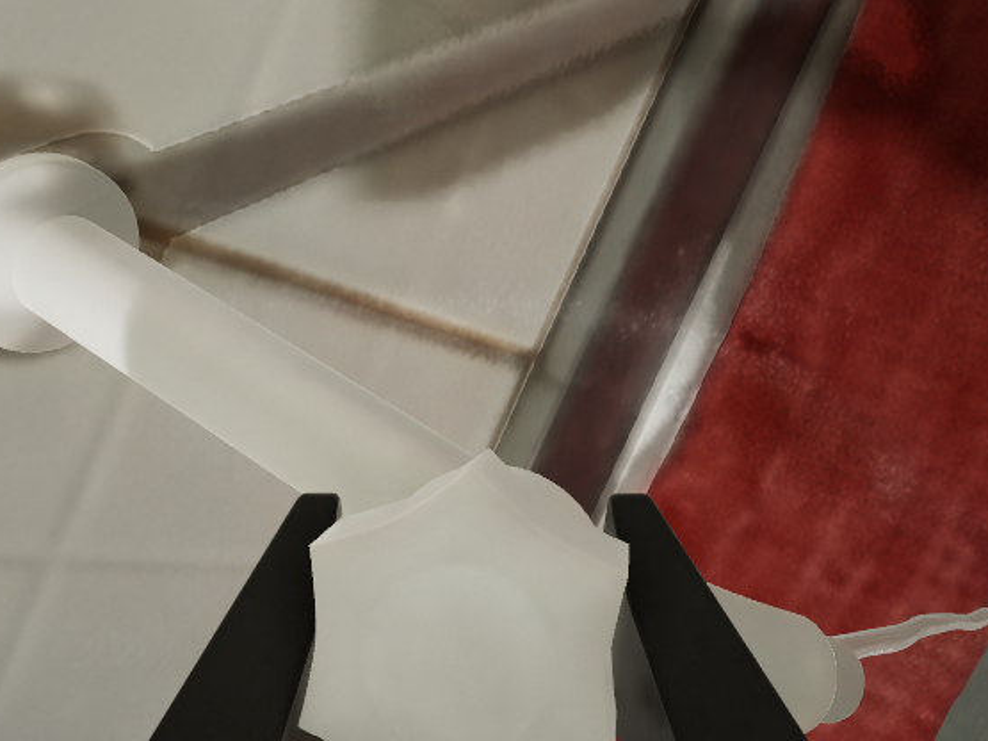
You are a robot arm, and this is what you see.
### The gripper needs to line up with the white wall tap located at (16,225); what side-to-side move does that take?
76 mm left.

### The white wall tap located at (16,225): how far in front of the fingers, along the direction the hand points?
82 mm.

